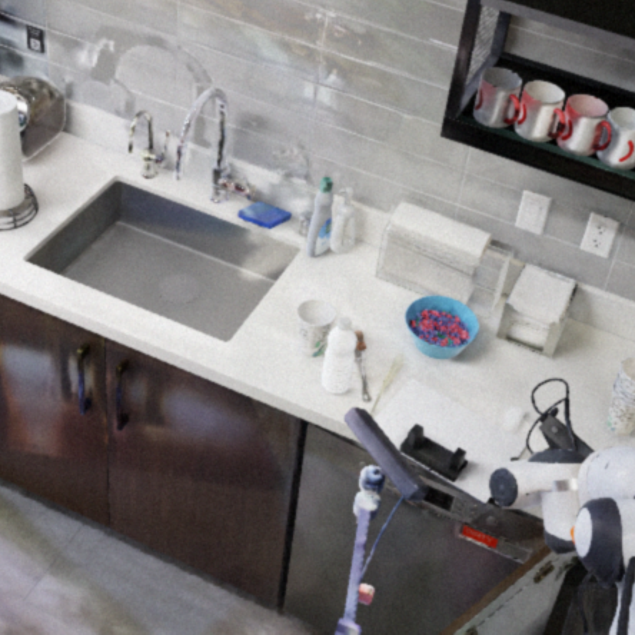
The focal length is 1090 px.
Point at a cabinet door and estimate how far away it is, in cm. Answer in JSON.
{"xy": [19, 422], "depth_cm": 286.1}
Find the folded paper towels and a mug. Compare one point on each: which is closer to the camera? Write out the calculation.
Folded paper towels: pixel (461, 232), depth ~ 263.3 cm
Mug: pixel (582, 138), depth ~ 210.2 cm
Compare the depths: 210.2 < 263.3
Closer to the camera: mug
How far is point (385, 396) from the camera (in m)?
2.43
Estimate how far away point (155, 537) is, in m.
2.89
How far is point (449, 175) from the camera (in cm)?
266.4
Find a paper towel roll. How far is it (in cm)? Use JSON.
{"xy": [3, 180], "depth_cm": 266.0}
